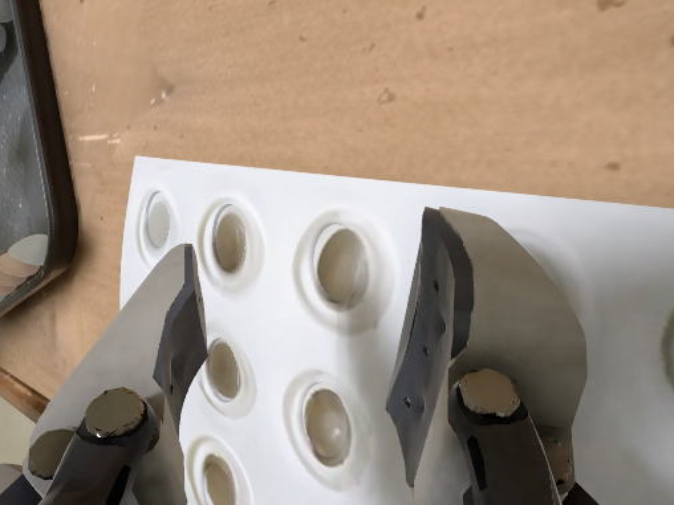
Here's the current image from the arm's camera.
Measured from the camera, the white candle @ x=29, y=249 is 43 centimetres away.
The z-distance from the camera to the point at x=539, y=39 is 19 centimetres.
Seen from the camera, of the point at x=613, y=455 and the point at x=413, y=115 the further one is the point at x=413, y=115.
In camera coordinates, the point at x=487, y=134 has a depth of 20 centimetres.
